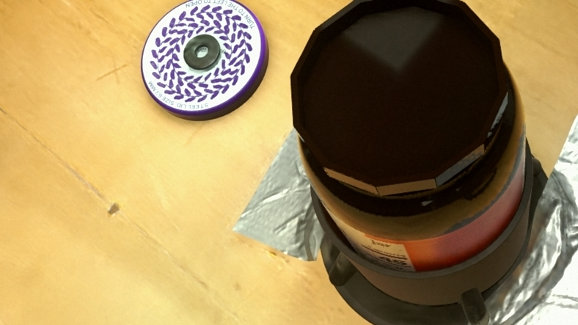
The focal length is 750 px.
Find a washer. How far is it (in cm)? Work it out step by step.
Location: (191, 62)
Edges: (188, 65), (215, 38)
Size in the image = √((215 - 188)² + (65 - 38)²) = 38 px
Real size ≈ 1.9 cm
Depth = focal length · real size / size in the image = 750 · 1.9 / 38 = 37.5 cm
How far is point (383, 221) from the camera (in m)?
0.22
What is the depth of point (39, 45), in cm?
41.0
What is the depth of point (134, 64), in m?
0.39
